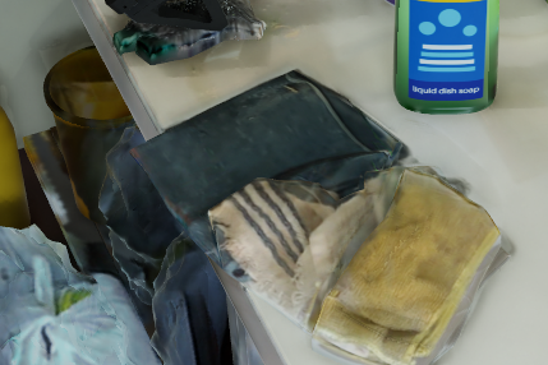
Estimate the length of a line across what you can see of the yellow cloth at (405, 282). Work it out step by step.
Real size ≈ 8.3 cm
Edge pixels: (356, 252), (463, 317)
Apparent size = sqrt((463 - 356)^2 + (317 - 252)^2) = 125 px
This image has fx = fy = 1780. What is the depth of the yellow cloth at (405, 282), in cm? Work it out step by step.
Distance = focal length * real size / apparent size = 1780 * 8.3 / 125 = 118.2 cm
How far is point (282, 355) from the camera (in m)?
1.169
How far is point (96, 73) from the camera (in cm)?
249.9
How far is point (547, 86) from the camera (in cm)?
137.2
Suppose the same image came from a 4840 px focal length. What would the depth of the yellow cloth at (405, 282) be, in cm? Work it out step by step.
Distance = focal length * real size / apparent size = 4840 * 8.3 / 125 = 321.4 cm
